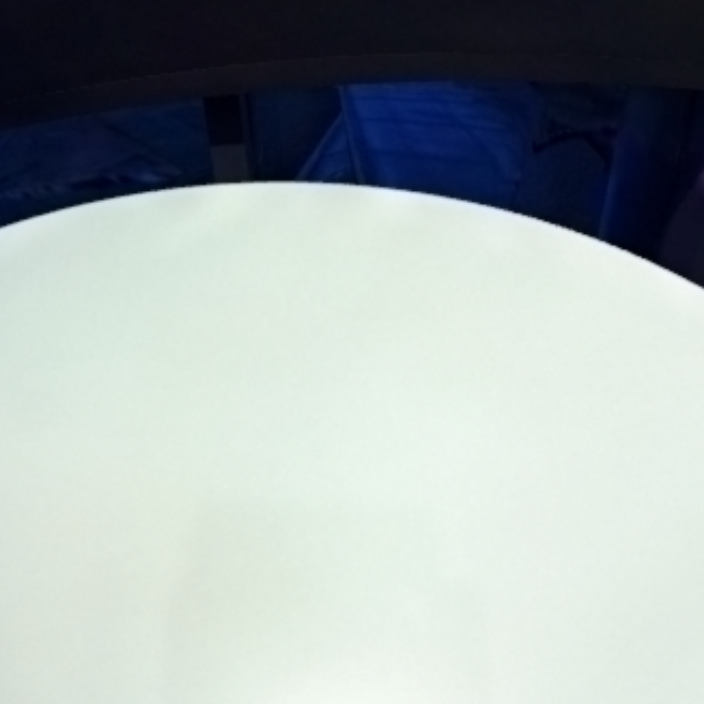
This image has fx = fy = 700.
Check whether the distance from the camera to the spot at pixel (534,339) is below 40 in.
Yes

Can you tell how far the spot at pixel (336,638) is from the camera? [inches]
10.3 in

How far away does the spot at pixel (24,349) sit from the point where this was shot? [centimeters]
40.0 cm

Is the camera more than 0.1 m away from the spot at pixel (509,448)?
Yes

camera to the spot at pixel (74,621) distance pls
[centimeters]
26.4 cm

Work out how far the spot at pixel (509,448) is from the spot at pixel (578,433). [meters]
0.039 m

